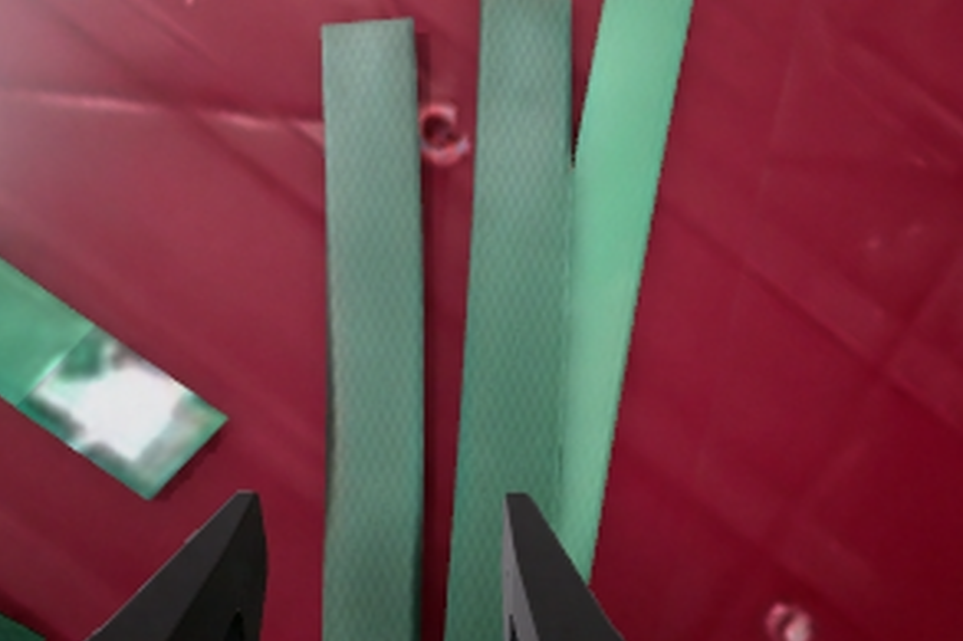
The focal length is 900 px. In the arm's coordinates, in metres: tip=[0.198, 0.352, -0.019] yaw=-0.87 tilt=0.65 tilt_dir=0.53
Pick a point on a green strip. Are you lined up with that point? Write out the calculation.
Green strip: at (373, 113)
Spot straight below the gripper: (374, 497)
Offset right in the image: about -0.001 m
Offset up in the image: about 0.065 m
Image right, in the arm's axes = (cos(yaw), sin(yaw)) = (cos(-0.87), sin(-0.87)) = (0.645, -0.764)
Image up, in the arm's axes = (-sin(yaw), cos(yaw)) = (0.764, 0.645)
Move = offset right * image right + offset up * image up = -0.001 * (0.645, -0.764) + 0.065 * (0.764, 0.645) = (0.049, 0.043) m
New position = tip + move = (0.198, 0.352) + (0.049, 0.043) = (0.247, 0.395) m
Length of the move = sqrt(0.049^2 + 0.043^2) = 0.065 m
Lined up (within 0.02 m)? 0.065 >= 0.02, so no
